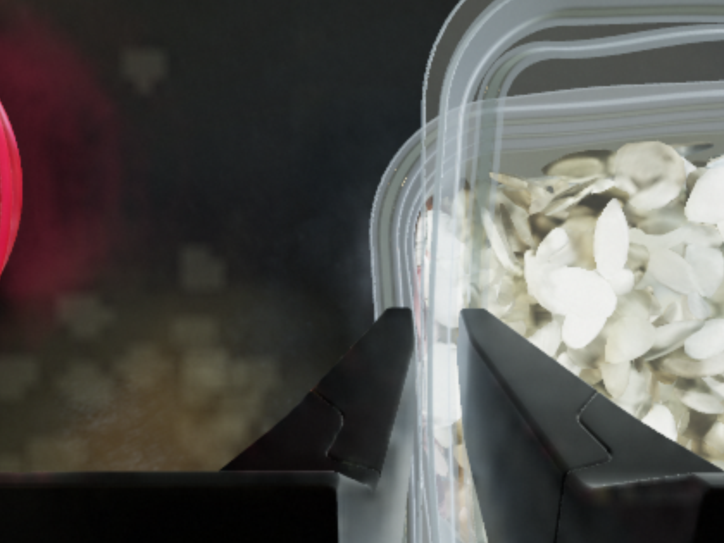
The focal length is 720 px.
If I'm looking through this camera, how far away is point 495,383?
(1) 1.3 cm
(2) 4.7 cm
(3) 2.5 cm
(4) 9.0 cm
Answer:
4
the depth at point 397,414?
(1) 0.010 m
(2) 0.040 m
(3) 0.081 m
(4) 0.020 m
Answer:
3
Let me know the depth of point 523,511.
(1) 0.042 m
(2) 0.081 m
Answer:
2
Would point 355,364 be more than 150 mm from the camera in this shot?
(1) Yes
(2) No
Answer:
2
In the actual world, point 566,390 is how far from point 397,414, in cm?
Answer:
2.0 cm
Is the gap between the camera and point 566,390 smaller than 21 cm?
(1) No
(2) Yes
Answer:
2
